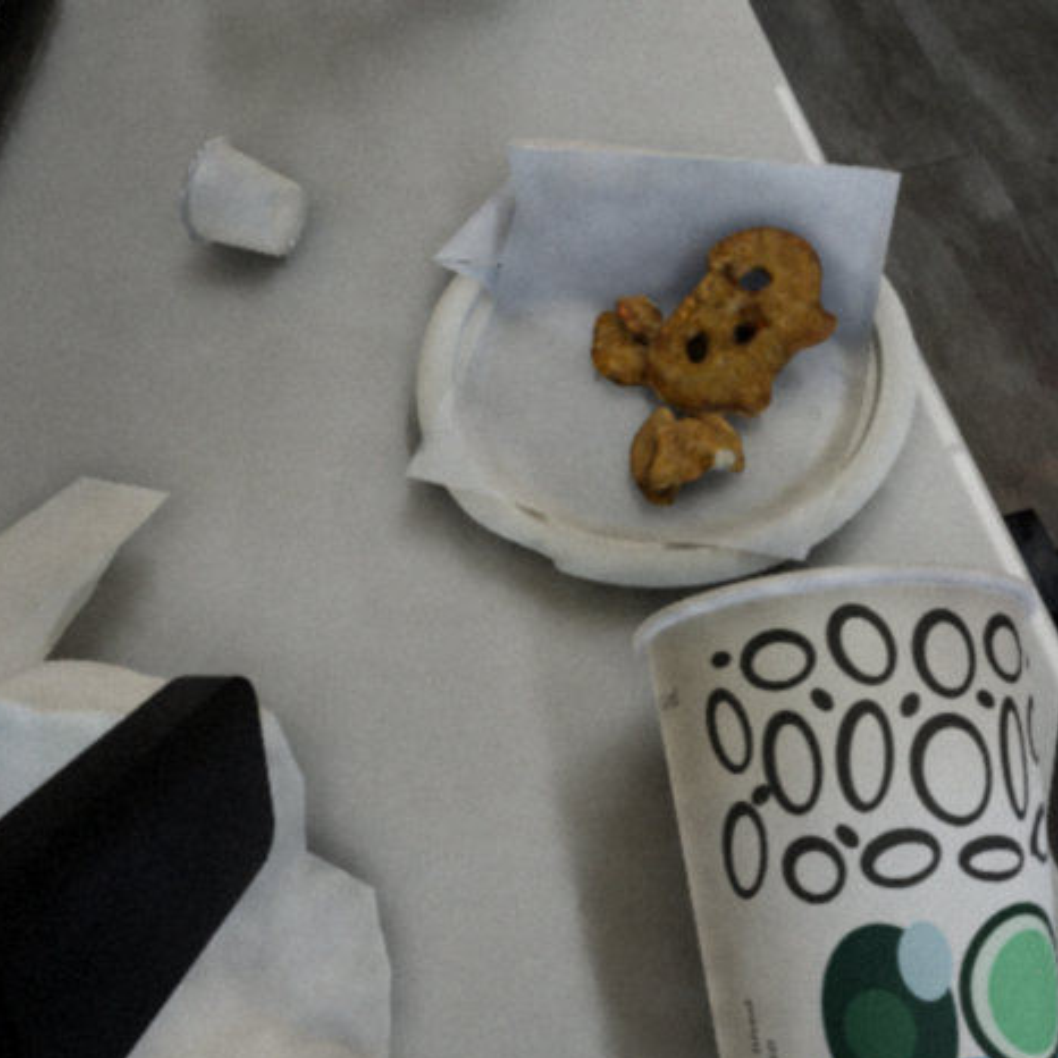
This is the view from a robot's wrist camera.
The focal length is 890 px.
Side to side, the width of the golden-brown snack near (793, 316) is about 3.6 cm.
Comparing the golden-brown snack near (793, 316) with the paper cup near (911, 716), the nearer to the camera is the paper cup.
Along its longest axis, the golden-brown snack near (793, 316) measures 6.1 cm.
